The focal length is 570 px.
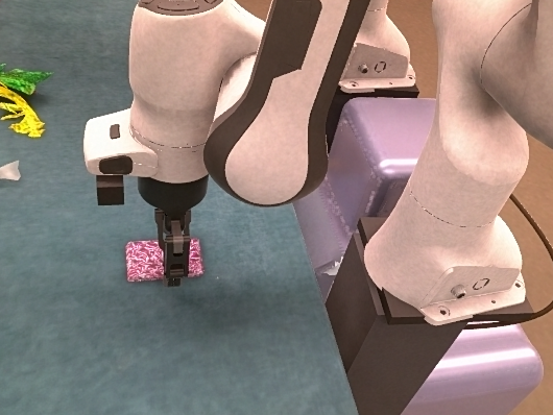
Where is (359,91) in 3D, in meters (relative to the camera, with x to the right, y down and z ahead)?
(0.154, -0.215, 1.054)

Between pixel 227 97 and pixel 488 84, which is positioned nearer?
pixel 227 97

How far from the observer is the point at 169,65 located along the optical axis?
0.472 metres

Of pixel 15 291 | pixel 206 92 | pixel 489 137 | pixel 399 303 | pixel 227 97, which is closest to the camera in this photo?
pixel 227 97

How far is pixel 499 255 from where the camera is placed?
694mm

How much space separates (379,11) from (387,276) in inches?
20.01

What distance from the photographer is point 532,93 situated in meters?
0.479

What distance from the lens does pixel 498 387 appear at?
1106 millimetres

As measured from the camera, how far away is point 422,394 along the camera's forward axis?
3.470ft

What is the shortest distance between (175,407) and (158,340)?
0.083 meters

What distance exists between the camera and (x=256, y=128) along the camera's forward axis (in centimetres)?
42.0

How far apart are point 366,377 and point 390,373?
0.037 meters

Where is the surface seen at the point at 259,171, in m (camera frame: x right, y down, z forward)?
(-0.013, -0.027, 0.434)

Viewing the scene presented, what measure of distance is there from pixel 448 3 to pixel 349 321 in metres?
0.454

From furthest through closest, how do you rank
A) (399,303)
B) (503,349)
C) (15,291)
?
(503,349) > (399,303) > (15,291)

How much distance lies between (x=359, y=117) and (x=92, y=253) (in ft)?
1.649

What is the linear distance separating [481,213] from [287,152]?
29.5cm

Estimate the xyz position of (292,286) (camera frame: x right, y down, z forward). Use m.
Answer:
(0.021, 0.101, 0.726)

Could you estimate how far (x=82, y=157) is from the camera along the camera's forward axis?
2.715 feet

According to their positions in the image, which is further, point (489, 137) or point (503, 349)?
point (503, 349)

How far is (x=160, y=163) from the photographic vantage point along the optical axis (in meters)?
0.546

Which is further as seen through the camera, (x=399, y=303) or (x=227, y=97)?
(x=399, y=303)

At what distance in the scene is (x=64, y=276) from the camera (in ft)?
2.232
